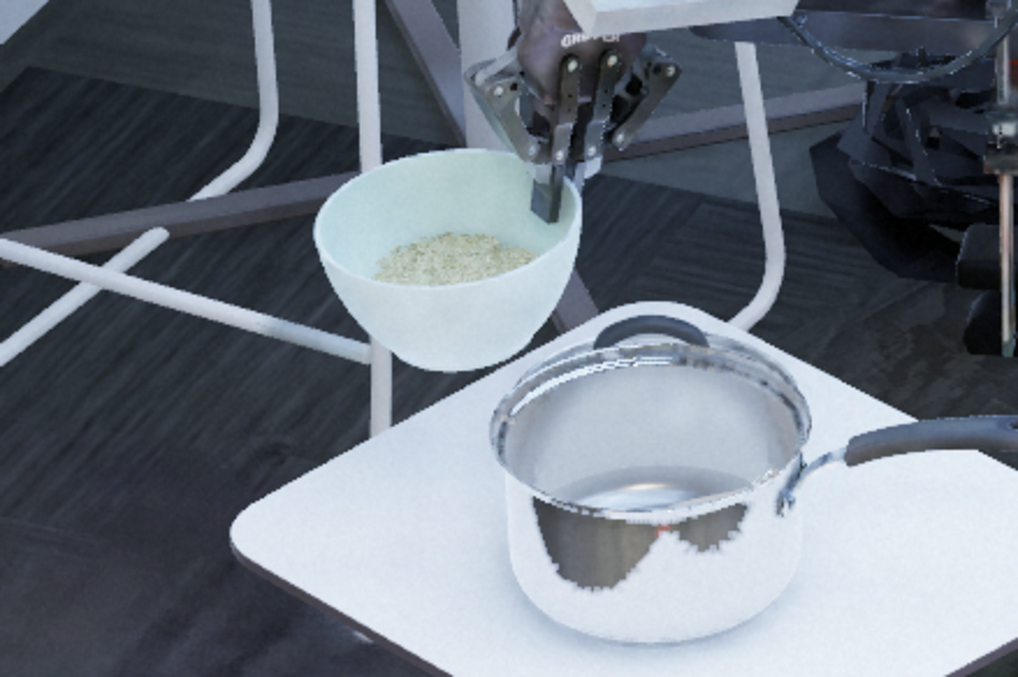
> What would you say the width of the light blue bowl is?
approx. 0.14 metres
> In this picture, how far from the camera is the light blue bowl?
approx. 3.96 metres
